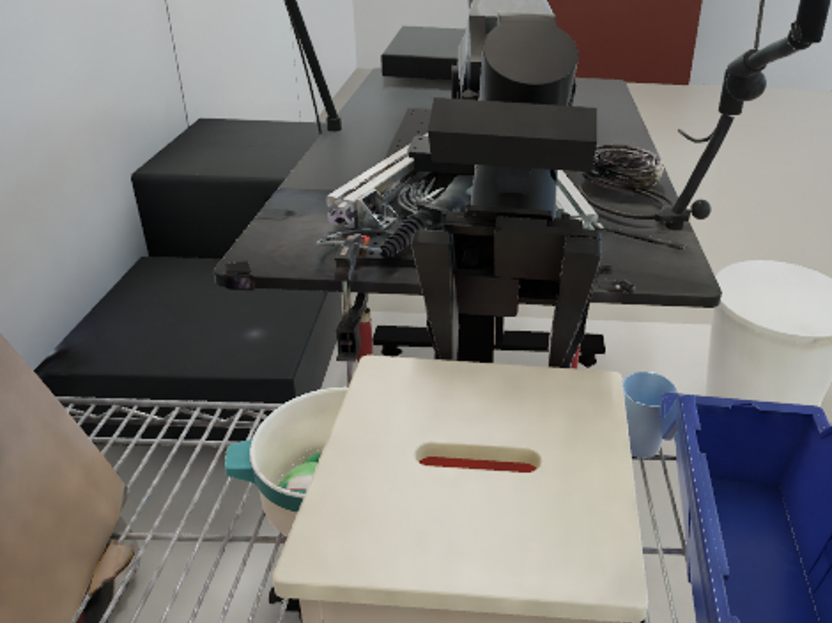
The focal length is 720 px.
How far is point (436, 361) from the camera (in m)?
0.41
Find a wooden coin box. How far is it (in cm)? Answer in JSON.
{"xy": [484, 588], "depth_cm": 28.4}
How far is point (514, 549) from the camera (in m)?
0.30
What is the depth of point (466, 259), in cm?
44.3
